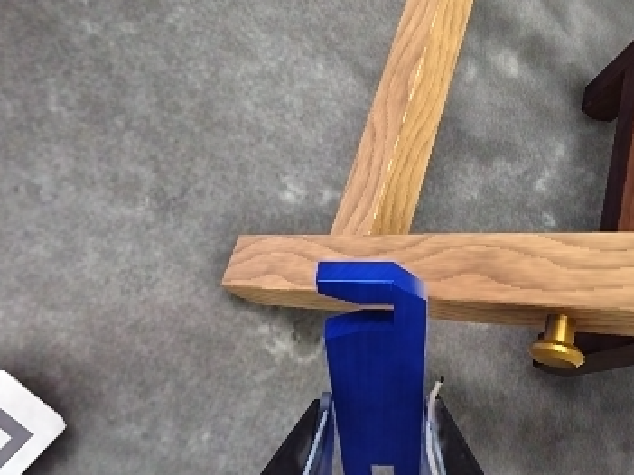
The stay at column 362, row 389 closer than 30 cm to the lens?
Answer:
Yes
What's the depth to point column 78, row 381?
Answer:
~18.7 cm
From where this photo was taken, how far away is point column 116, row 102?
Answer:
~20.2 cm
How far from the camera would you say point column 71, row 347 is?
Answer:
~18.7 cm
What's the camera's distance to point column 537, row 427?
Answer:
~25.3 cm
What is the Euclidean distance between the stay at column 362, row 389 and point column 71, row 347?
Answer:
~10.1 cm
